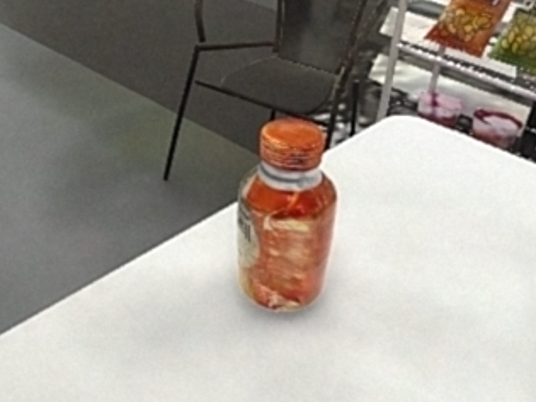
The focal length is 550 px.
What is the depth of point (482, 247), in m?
0.48
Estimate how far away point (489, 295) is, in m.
0.43
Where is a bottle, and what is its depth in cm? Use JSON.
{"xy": [290, 237], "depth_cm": 34.6}
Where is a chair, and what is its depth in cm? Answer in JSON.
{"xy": [285, 79], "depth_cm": 181.1}
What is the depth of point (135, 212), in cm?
177.1
